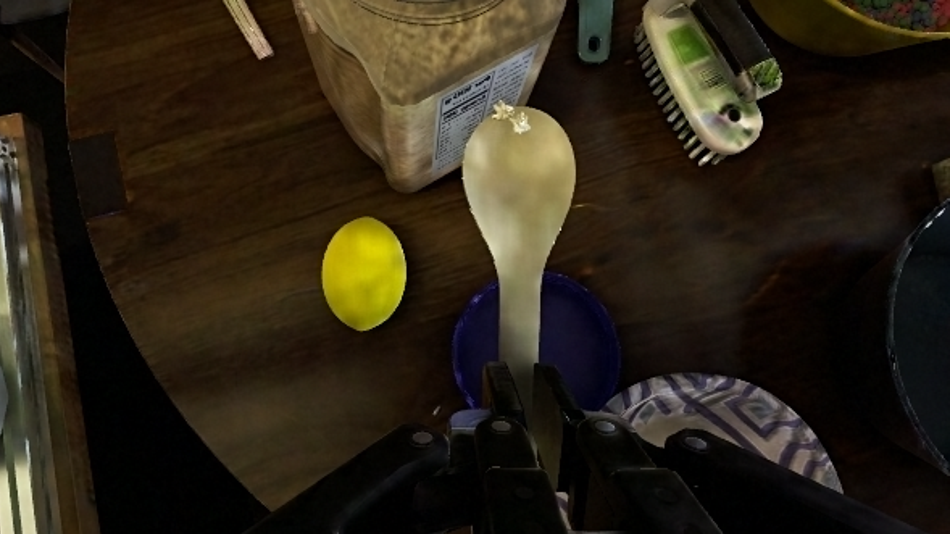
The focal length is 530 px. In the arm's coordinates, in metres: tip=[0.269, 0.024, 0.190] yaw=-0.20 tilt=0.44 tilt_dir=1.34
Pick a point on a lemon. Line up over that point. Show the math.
Lemon: pixel (354, 268)
Going straight down, the gripper lands at: (470, 384)
Gap right in the image ~ -0.065 m
Gap up in the image ~ 0.057 m
Image right, in the arm's axes = (cos(yaw), sin(yaw)) = (cos(-0.20), sin(-0.20)) = (0.980, -0.199)
Image up, in the arm's axes = (-sin(yaw), cos(yaw)) = (0.199, 0.980)
Move = gap right * image right + gap up * image up = -0.065 * (0.980, -0.199) + 0.057 * (0.199, 0.980) = (-0.052, 0.069) m
Target = tip + move = (0.269, 0.024) + (-0.052, 0.069) = (0.217, 0.093) m
Length of the move = sqrt((-0.052)**2 + 0.069**2) = 0.086 m
Already lined up (within 0.02 m)? 0.086 >= 0.02, so no
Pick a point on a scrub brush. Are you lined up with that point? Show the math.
Scrub brush: pixel (721, 115)
Going straight down, the gripper lands at: (470, 384)
Gap right in the image ~ 0.143 m
Gap up in the image ~ 0.157 m
Image right, in the arm's axes = (cos(yaw), sin(yaw)) = (cos(-0.20), sin(-0.20)) = (0.980, -0.199)
Image up, in the arm's axes = (-sin(yaw), cos(yaw)) = (0.199, 0.980)
Move = gap right * image right + gap up * image up = 0.143 * (0.980, -0.199) + 0.157 * (0.199, 0.980) = (0.171, 0.125) m
Target = tip + move = (0.269, 0.024) + (0.171, 0.125) = (0.440, 0.149) m
Length of the move = sqrt(0.171**2 + 0.125**2) = 0.212 m
Lined up (within 0.02 m)? 0.212 >= 0.02, so no
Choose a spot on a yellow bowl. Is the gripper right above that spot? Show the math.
Yellow bowl: pixel (812, 18)
Going straight down, the gripper lands at: (470, 384)
Gap right in the image ~ 0.192 m
Gap up in the image ~ 0.212 m
Image right, in the arm's axes = (cos(yaw), sin(yaw)) = (cos(-0.20), sin(-0.20)) = (0.980, -0.199)
Image up, in the arm's axes = (-sin(yaw), cos(yaw)) = (0.199, 0.980)
Move = gap right * image right + gap up * image up = 0.192 * (0.980, -0.199) + 0.212 * (0.199, 0.980) = (0.230, 0.170) m
Target = tip + move = (0.269, 0.024) + (0.230, 0.170) = (0.499, 0.194) m
Length of the move = sqrt(0.230**2 + 0.170**2) = 0.286 m
Lined up (within 0.02 m)? 0.286 >= 0.02, so no
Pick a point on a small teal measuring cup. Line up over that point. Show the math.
Small teal measuring cup: pixel (595, 13)
Going straight down, the gripper lands at: (470, 384)
Gap right in the image ~ 0.075 m
Gap up in the image ~ 0.232 m
Image right, in the arm's axes = (cos(yaw), sin(yaw)) = (cos(-0.20), sin(-0.20)) = (0.980, -0.199)
Image up, in the arm's axes = (-sin(yaw), cos(yaw)) = (0.199, 0.980)
Move = gap right * image right + gap up * image up = 0.075 * (0.980, -0.199) + 0.232 * (0.199, 0.980) = (0.120, 0.212) m
Target = tip + move = (0.269, 0.024) + (0.120, 0.212) = (0.389, 0.236) m
Length of the move = sqrt(0.120**2 + 0.212**2) = 0.244 m
Already lined up (within 0.02 m)? 0.244 >= 0.02, so no
